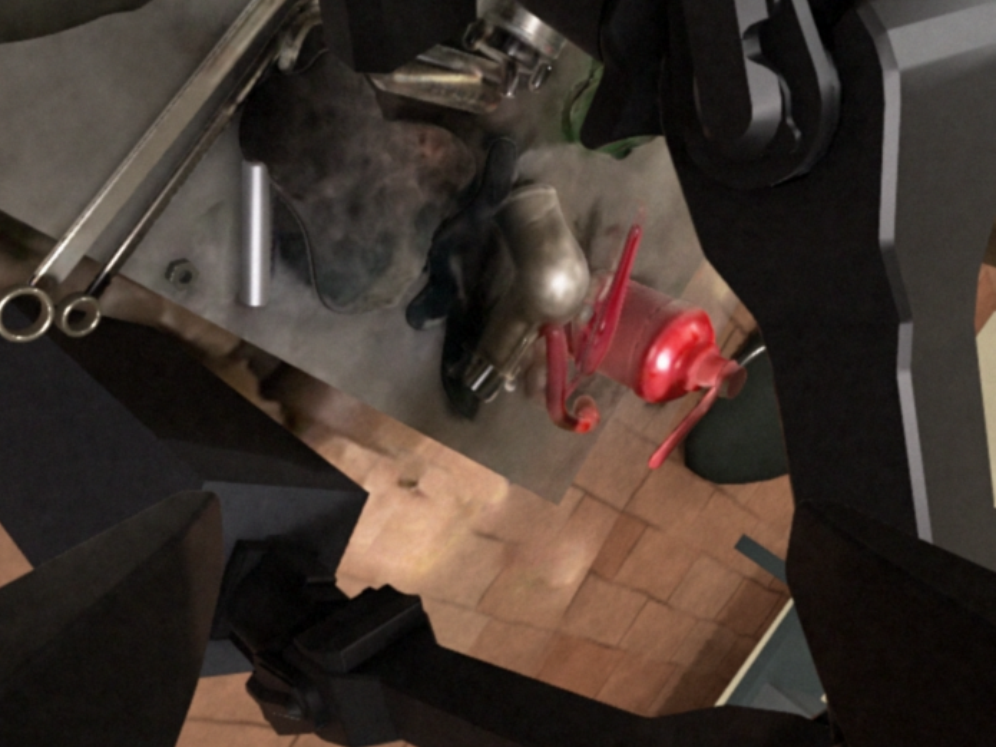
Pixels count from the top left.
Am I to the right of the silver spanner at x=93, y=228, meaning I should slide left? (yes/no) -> yes
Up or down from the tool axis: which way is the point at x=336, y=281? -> Shift down.
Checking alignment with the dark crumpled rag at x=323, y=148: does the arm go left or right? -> Left, as far as I can tell.
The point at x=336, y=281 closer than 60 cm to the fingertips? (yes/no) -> yes
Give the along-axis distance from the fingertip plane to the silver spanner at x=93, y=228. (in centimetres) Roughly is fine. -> Roughly 34 cm.
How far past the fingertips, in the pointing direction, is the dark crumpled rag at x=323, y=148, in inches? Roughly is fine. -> 16 in.
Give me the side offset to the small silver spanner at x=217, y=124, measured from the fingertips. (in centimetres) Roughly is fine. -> Probably 12 cm to the left.
